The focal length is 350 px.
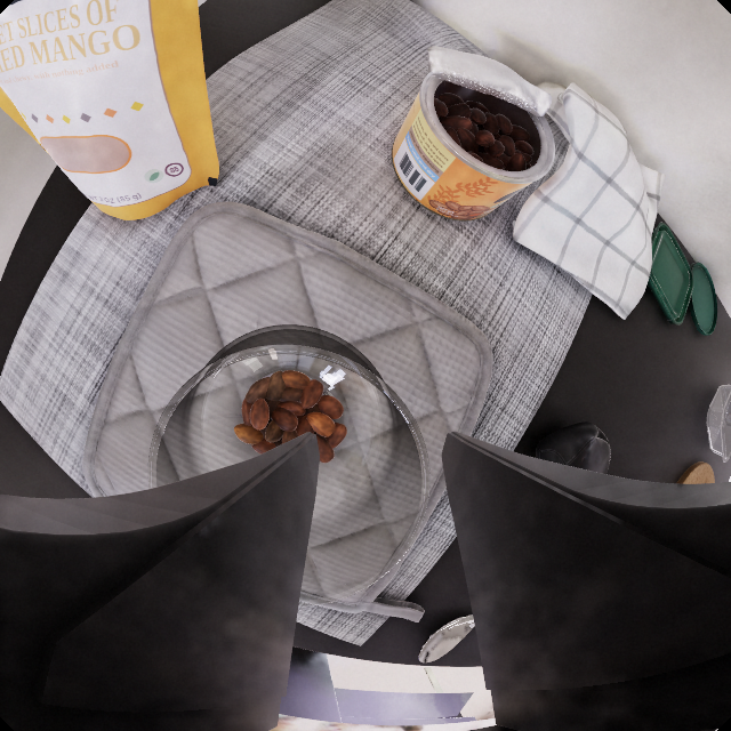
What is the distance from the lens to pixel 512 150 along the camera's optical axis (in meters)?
0.170

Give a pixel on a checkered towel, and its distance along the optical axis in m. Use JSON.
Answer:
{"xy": [605, 222], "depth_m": 0.196}

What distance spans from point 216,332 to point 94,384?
9.0cm

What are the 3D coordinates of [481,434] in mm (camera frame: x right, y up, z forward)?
(76, -45, 216)

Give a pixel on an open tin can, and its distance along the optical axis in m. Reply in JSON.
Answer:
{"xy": [450, 198], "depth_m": 0.182}

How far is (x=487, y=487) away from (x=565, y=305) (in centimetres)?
21.8

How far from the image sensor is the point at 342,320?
0.611 ft

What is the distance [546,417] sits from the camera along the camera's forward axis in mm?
229

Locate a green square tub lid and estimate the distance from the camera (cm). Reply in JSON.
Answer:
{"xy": [675, 268], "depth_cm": 26.1}

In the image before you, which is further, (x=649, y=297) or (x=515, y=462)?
(x=649, y=297)

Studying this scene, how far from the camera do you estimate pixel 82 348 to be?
16.5 centimetres

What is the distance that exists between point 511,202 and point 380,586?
10.94 inches

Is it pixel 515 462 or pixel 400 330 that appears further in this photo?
pixel 400 330

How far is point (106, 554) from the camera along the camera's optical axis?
17 millimetres

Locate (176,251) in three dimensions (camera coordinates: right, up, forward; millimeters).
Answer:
(-107, 64, 171)

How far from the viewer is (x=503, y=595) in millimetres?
52

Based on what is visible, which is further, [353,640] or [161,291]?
[353,640]

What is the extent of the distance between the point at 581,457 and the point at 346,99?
283 mm

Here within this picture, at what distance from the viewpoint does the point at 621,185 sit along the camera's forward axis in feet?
0.565

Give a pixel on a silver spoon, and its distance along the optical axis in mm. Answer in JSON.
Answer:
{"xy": [439, 641], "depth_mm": 213}

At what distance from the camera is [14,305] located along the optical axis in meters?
0.153
